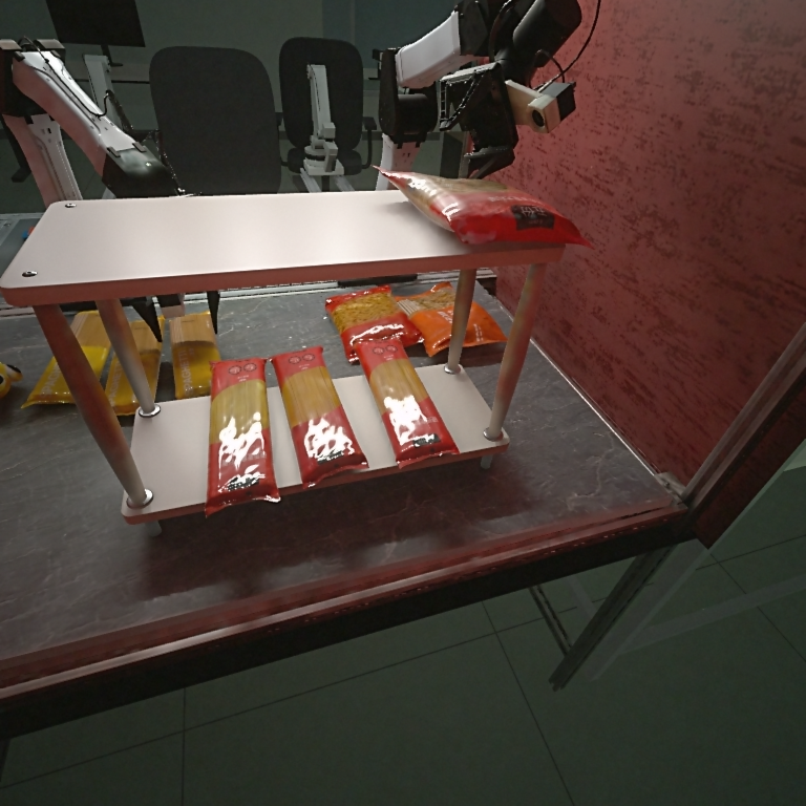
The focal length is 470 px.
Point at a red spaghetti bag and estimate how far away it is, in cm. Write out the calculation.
Position in the image: (336, 444)
Endpoints: (287, 422), (342, 408)
Span in pixels = √((342 − 287)² + (422 − 408)²) = 57 px
True span ≈ 7.7 cm
Distance = focal length × true span ÷ span in pixels = 470 × 7.7 ÷ 57 = 63.5 cm
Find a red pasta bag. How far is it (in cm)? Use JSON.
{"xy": [439, 198], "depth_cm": 46.5}
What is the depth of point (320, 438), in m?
0.608
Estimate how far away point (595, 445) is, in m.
0.772
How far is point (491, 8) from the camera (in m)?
0.604
